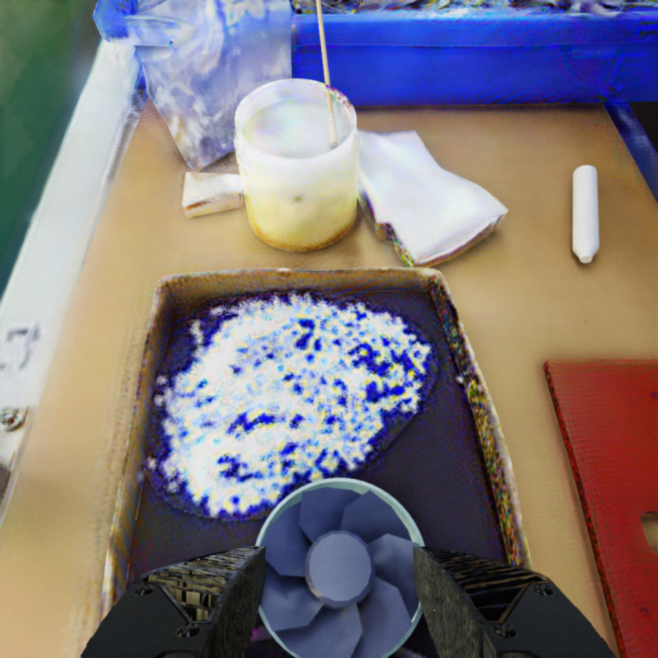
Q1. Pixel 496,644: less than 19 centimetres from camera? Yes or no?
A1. Yes.

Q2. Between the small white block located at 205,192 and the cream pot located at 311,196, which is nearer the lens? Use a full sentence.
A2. Of the small white block located at 205,192 and the cream pot located at 311,196, the one nearer the lens is the cream pot.

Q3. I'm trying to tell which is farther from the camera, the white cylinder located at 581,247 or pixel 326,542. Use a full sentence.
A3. Of the white cylinder located at 581,247 and pixel 326,542, the one sitting further away is the white cylinder located at 581,247.

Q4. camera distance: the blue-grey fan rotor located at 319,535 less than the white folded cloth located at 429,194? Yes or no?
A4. Yes.

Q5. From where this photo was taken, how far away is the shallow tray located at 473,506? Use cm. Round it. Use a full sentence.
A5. The camera is separated from the shallow tray located at 473,506 by 22 centimetres.

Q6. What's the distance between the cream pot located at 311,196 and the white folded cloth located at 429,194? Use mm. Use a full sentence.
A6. The distance from the cream pot located at 311,196 to the white folded cloth located at 429,194 is 80 millimetres.

